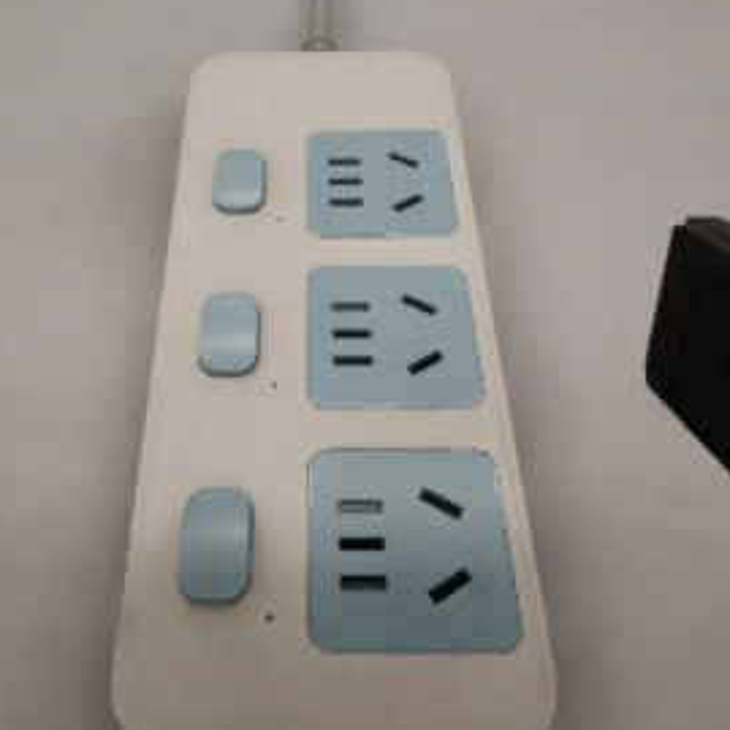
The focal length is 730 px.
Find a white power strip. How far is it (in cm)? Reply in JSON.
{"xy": [286, 568], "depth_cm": 12.1}
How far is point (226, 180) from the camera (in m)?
0.167
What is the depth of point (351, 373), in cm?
14.2
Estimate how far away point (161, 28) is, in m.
0.251
